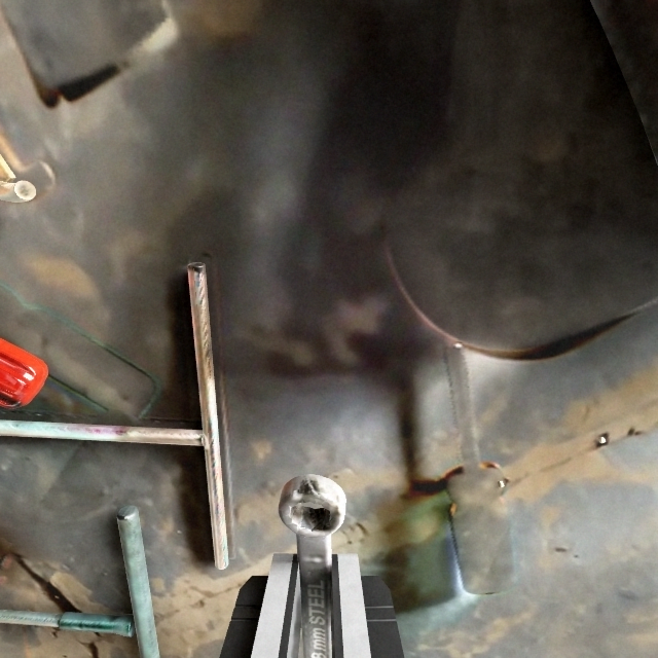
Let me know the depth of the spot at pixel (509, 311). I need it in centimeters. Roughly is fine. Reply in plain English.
In this image, the depth of the spot at pixel (509, 311) is roughly 24 centimetres.
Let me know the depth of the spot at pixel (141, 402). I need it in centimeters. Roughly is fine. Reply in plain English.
In this image, the depth of the spot at pixel (141, 402) is roughly 26 centimetres.
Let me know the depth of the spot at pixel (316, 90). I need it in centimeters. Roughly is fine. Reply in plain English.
In this image, the depth of the spot at pixel (316, 90) is roughly 20 centimetres.
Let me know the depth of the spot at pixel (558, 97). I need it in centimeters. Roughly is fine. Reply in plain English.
In this image, the depth of the spot at pixel (558, 97) is roughly 20 centimetres.
